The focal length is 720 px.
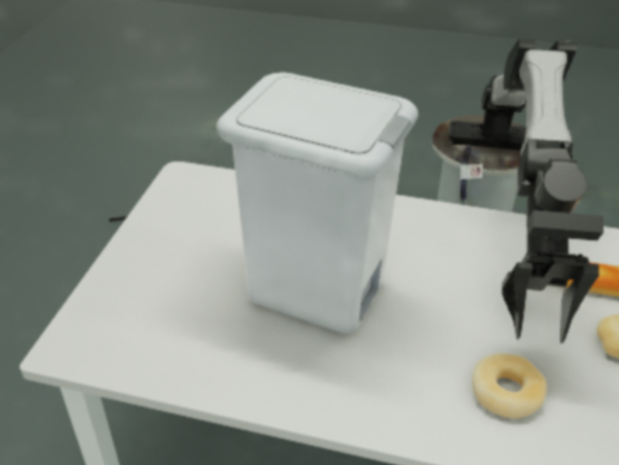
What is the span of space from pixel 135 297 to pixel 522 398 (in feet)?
2.091

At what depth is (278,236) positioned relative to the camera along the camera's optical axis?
1078 millimetres

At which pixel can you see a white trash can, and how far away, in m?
(327,276), 1.083 m

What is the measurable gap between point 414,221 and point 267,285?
36.5 centimetres

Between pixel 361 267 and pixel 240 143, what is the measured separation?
25.4cm

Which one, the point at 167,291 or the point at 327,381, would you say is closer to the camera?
the point at 327,381

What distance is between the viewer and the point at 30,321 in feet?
7.186

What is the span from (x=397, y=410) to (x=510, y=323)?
26.5 centimetres

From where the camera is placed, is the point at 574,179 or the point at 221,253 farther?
the point at 221,253

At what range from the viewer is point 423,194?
2737 millimetres

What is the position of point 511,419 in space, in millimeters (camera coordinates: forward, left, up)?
(1024, -287, -266)

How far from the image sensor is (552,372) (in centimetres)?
109.3

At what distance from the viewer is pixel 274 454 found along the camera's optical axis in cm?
183.5

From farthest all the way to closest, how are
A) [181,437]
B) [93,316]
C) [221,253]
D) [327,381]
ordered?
[181,437]
[221,253]
[93,316]
[327,381]

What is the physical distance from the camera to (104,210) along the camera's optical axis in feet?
8.648

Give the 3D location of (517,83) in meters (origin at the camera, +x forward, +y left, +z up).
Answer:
(1.263, -0.356, 0.255)

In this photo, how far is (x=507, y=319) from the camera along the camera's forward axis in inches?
46.43

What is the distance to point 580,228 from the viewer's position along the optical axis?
95.9 cm

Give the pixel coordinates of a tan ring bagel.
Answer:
[515,371]
